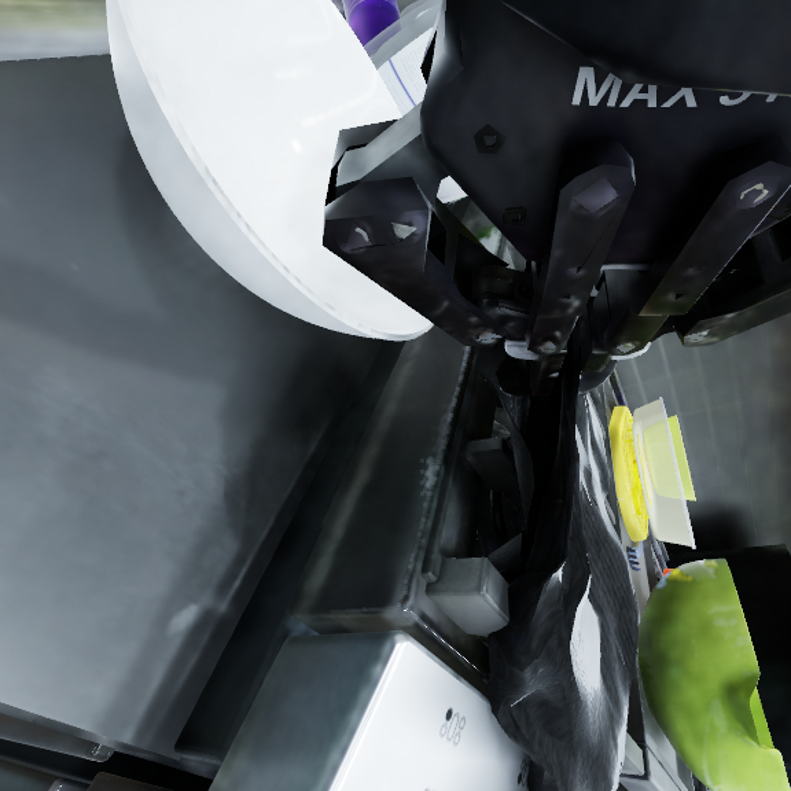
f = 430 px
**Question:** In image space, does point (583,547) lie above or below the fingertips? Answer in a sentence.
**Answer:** Point (583,547) appears below the fingertips in the photo.

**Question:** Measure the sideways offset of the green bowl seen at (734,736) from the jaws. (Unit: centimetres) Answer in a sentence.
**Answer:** The lateral shift required before the jaws line up with the green bowl seen at (734,736) is 14.7 centimeters to the right.

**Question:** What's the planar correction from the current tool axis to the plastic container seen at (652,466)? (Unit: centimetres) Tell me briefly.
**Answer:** Shift 16.6 centimeters to the right and 3.9 centimeters up.

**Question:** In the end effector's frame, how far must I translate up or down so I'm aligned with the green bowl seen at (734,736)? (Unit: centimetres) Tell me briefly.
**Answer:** Go 17.7 centimeters down.

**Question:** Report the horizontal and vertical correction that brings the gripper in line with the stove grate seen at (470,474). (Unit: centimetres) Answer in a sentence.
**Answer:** In the wrist camera view, aligning the jaws with the stove grate seen at (470,474) takes a move of 3.5 centimeters to the left and 3.2 centimeters down.

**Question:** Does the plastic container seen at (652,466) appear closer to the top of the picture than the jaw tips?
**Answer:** No.

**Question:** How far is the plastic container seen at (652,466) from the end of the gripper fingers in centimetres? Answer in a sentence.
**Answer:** From the fingertips, the distance to the plastic container seen at (652,466) comes to 35.8 centimeters.

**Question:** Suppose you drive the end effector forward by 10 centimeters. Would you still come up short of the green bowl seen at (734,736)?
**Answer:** yes

